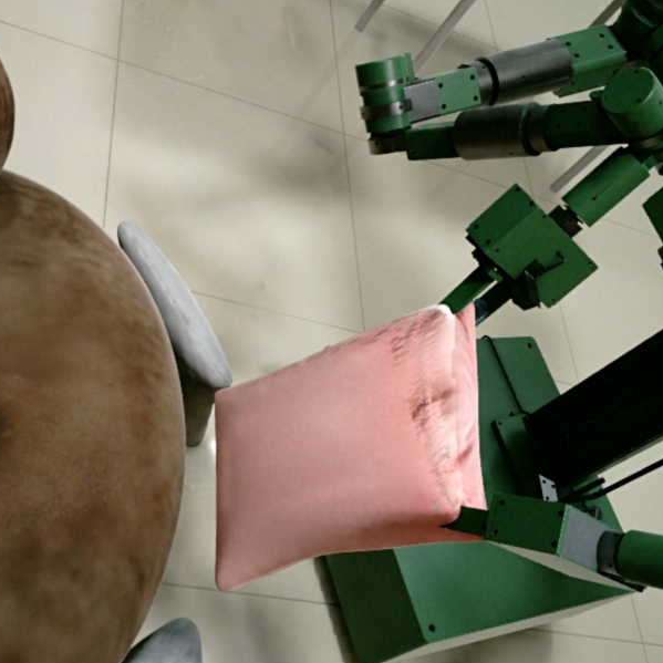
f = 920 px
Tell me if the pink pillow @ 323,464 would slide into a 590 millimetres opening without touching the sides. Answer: Yep.
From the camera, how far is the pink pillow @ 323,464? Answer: That's 1006 millimetres.
